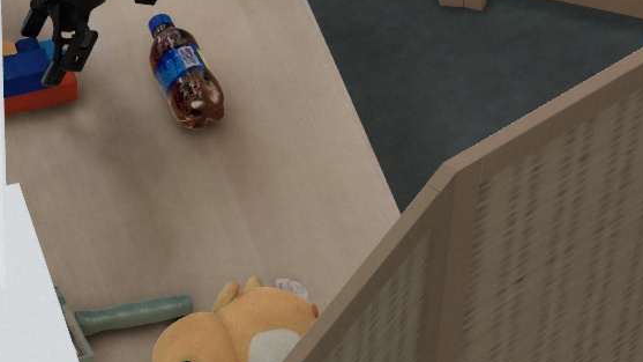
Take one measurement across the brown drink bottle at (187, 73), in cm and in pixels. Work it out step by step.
Real size ≈ 6.4 cm
Edges: (160, 88), (207, 63)
Size in pixels = √((207 - 160)² + (88 - 63)²) = 53 px
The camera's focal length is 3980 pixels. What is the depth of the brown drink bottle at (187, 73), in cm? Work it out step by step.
Depth = focal length · real size / size in pixels = 3980 · 6.4 / 53 = 480.6 cm
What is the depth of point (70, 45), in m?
4.592
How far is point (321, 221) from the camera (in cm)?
460.2
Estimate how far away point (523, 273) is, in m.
3.603
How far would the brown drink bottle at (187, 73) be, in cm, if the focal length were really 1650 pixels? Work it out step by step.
Depth = focal length · real size / size in pixels = 1650 · 6.4 / 53 = 199.2 cm
